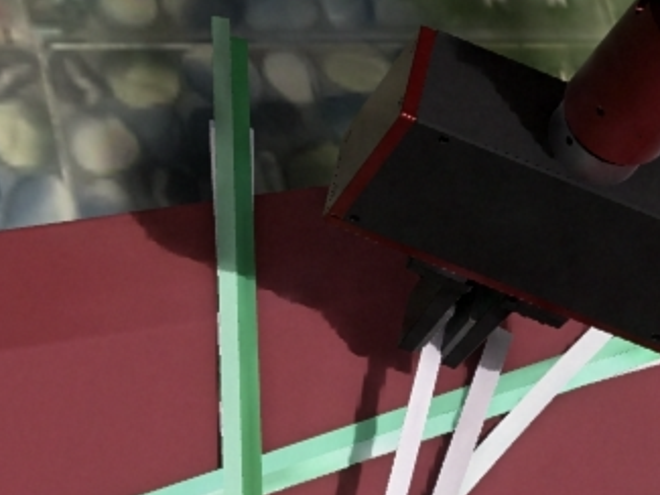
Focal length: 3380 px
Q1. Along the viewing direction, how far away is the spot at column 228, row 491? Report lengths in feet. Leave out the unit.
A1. 4.4

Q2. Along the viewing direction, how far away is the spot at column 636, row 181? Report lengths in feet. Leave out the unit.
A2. 4.1

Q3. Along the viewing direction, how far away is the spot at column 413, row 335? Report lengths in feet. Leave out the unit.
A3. 4.5

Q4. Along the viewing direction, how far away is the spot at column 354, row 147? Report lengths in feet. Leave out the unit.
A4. 4.3

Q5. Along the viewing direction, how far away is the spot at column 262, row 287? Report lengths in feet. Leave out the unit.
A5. 4.6

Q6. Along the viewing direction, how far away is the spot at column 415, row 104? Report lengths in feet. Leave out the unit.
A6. 4.1

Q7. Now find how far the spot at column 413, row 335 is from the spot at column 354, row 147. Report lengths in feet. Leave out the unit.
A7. 0.4

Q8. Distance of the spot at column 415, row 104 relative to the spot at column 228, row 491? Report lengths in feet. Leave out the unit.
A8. 0.7

